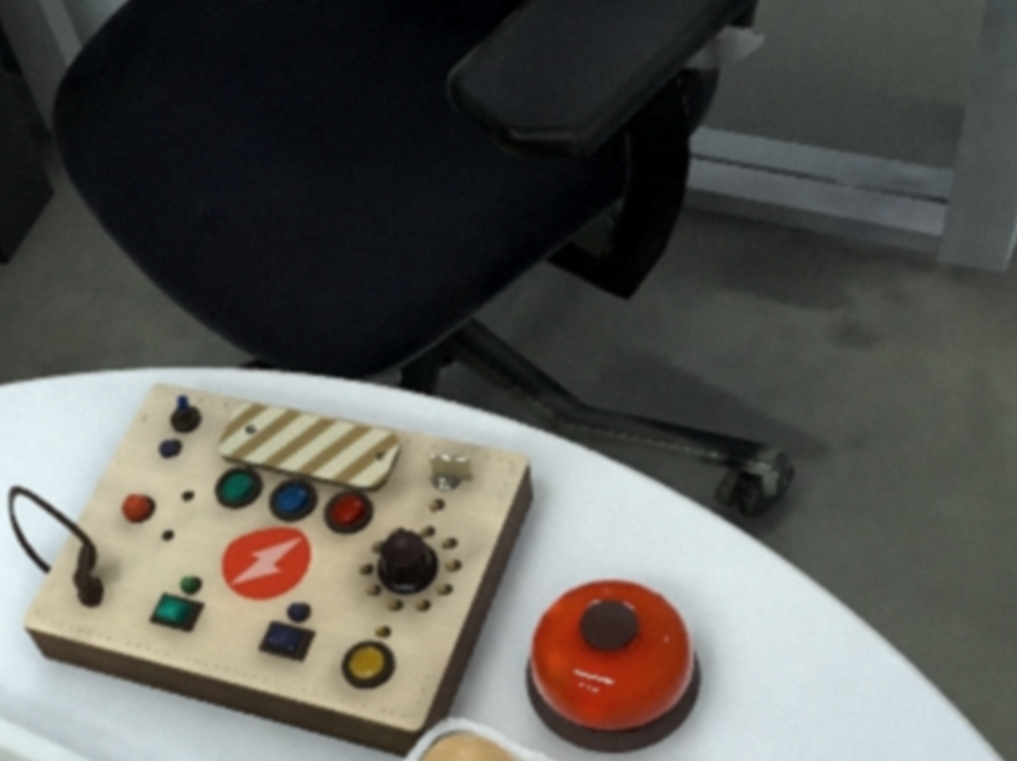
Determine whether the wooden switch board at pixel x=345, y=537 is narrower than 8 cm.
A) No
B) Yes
A
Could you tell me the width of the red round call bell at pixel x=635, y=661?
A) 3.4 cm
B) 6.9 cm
B
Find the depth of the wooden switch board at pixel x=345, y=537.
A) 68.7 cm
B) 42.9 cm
A
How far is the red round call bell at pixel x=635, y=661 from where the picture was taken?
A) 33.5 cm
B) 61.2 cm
B
